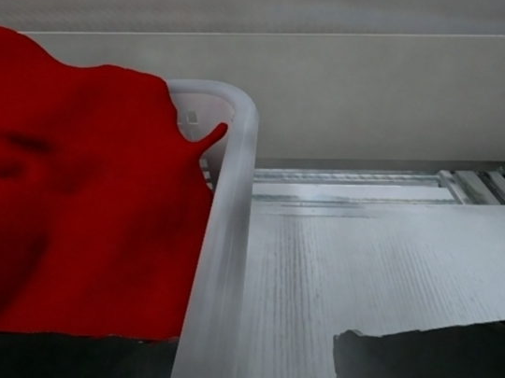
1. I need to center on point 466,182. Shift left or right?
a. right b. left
a
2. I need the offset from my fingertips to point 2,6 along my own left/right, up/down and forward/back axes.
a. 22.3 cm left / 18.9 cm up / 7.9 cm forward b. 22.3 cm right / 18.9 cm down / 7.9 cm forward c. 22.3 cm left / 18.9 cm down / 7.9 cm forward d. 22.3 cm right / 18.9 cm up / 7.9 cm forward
a
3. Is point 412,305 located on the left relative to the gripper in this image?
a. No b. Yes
a
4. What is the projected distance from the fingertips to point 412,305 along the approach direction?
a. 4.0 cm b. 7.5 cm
b
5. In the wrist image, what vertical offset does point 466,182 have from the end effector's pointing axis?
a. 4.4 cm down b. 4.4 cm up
b
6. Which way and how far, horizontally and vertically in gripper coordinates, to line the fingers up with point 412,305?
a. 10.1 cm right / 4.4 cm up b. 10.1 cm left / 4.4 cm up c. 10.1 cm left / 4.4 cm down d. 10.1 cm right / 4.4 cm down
d
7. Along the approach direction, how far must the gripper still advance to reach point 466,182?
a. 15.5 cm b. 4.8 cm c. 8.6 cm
a
